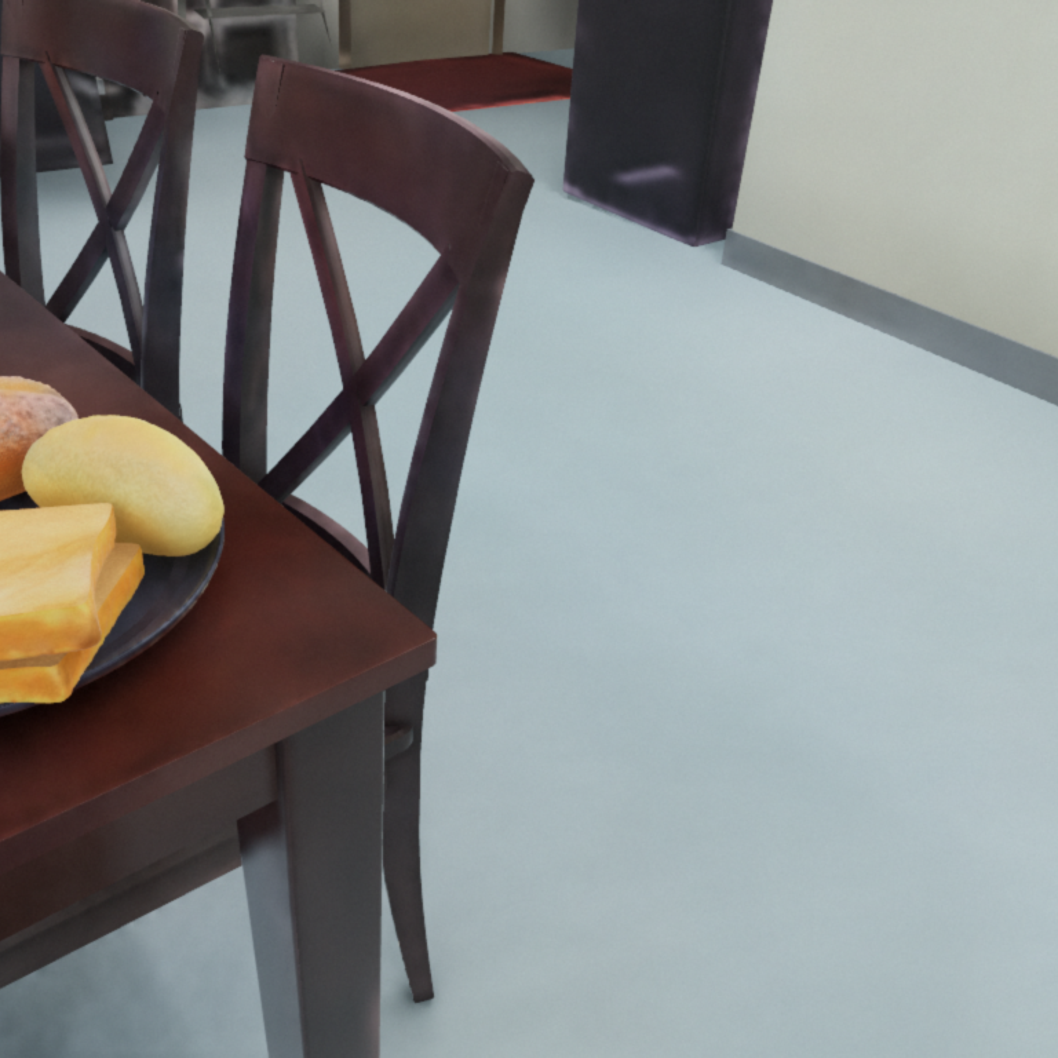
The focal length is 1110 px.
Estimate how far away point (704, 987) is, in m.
1.253
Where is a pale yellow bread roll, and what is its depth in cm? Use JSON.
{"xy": [95, 458], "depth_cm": 54.7}
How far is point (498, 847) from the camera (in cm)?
140.3
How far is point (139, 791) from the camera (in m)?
0.462
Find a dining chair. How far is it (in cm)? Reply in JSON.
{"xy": [171, 46], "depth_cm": 112.9}
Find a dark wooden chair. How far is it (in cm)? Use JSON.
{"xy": [447, 170], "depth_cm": 83.0}
